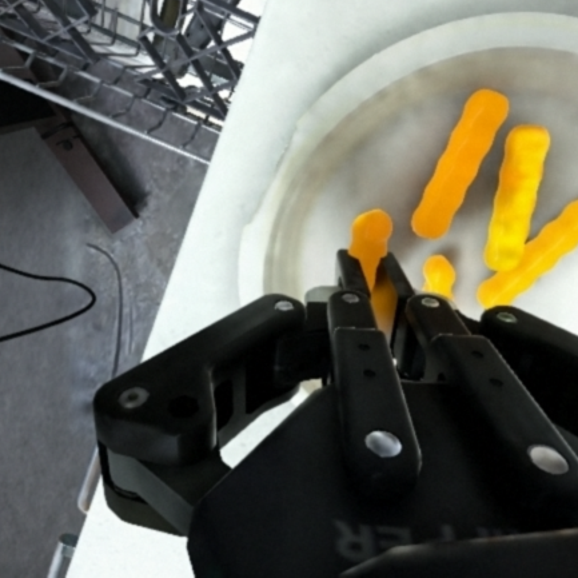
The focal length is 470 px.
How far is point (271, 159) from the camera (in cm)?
17.4
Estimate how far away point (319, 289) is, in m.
0.143
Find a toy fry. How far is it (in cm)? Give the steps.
Pixel: (369, 239)
Opposite edges: (351, 245), (387, 253)
Size in the image = √((387 − 351)² + (253 − 245)²) = 37 px
True size ≈ 1.3 cm
Distance = focal length × true size / size in the image = 470 × 1.3 / 37 = 16.5 cm
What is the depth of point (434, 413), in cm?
9.0
